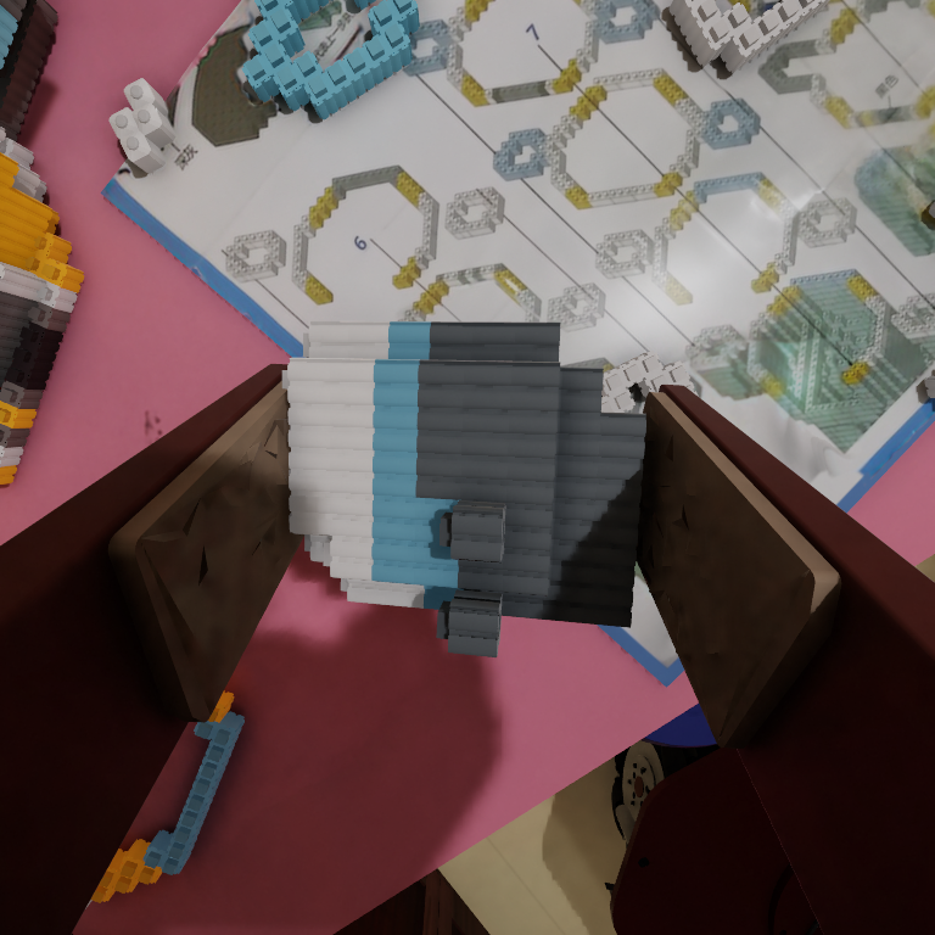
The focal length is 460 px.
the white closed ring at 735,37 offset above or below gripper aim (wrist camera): Up 6.9cm.
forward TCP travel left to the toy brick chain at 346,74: 8.5cm.
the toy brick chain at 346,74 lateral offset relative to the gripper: Left 3.3cm.
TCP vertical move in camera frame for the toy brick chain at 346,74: Up.
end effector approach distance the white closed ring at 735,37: 9.3cm.
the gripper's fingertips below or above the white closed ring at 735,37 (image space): Below.
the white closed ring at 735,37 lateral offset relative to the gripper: Right 6.5cm.
